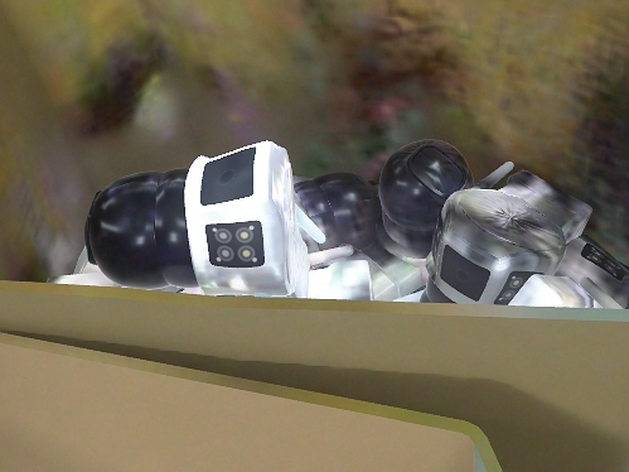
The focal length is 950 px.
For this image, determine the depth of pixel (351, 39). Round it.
83 cm from the camera.
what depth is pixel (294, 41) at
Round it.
Roughly 85 cm from the viewpoint.
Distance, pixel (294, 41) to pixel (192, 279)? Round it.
~29 cm
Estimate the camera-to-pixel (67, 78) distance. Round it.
It's roughly 84 cm from the lens.
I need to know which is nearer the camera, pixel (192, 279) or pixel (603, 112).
It's pixel (192, 279).
